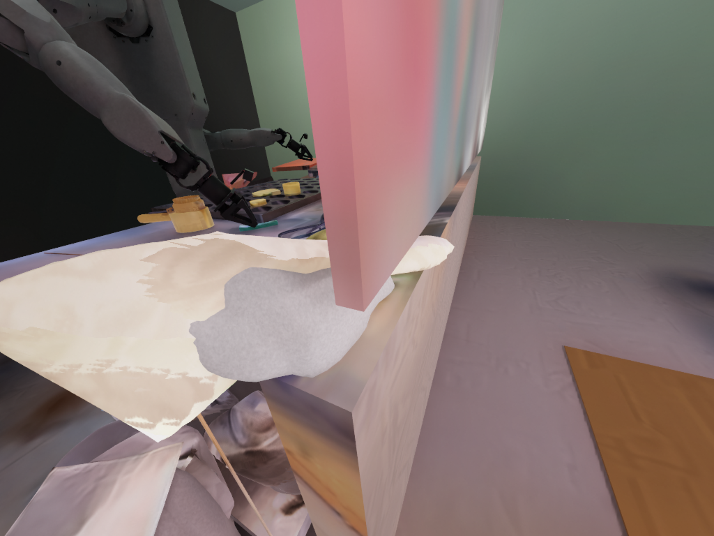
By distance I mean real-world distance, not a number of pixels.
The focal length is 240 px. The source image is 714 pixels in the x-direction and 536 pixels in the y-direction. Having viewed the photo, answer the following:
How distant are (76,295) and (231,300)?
11.2cm

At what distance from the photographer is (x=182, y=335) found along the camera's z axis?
21.6cm

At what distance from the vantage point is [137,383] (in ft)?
0.652

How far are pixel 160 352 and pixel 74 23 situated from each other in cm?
106.1

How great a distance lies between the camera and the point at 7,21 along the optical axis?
497 mm

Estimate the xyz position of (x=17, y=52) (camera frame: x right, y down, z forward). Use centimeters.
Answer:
(-74.5, -47.3, 53.1)

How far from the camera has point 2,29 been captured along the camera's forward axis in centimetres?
50.4

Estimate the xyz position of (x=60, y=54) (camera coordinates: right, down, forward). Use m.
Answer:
(-0.621, -0.446, 0.506)

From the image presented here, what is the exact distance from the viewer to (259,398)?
0.573 metres

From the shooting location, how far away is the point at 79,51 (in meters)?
0.524

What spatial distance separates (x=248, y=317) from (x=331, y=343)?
0.091 meters

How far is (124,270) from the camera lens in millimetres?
209

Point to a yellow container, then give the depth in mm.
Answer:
(188, 211), 699 mm

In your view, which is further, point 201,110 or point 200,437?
point 201,110

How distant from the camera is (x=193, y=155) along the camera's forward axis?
57.4 cm

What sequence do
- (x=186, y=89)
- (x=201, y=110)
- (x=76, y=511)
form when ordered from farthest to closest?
(x=201, y=110) > (x=186, y=89) > (x=76, y=511)

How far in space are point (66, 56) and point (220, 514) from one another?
3.309ft

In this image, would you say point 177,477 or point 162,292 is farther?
point 177,477
